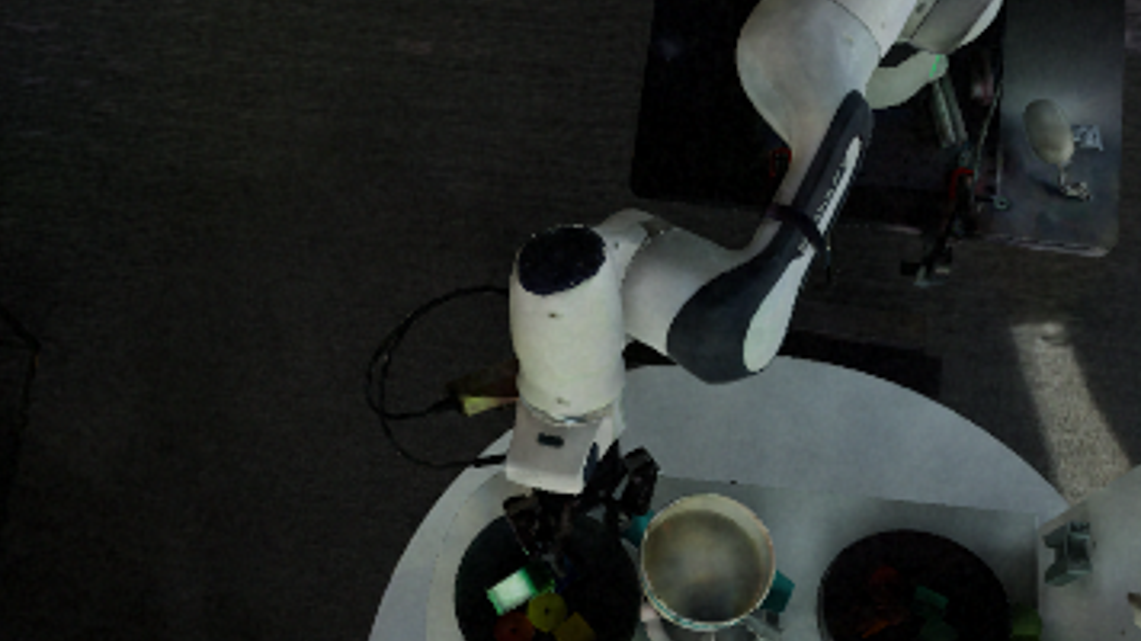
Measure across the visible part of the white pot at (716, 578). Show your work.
Actual size ≈ 12.7 cm
Edges: (683, 497), (733, 624)
Size in the image = √((733 - 683)² + (624 - 497)²) = 136 px
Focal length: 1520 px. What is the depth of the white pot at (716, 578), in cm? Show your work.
Depth = focal length × actual size / size in the image = 1520 × 12.7 / 136 = 141.9 cm
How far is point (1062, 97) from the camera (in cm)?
195.2
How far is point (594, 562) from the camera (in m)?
1.46
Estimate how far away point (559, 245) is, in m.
1.16
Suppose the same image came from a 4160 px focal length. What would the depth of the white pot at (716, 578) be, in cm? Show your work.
Depth = focal length × actual size / size in the image = 4160 × 12.7 / 136 = 388.5 cm
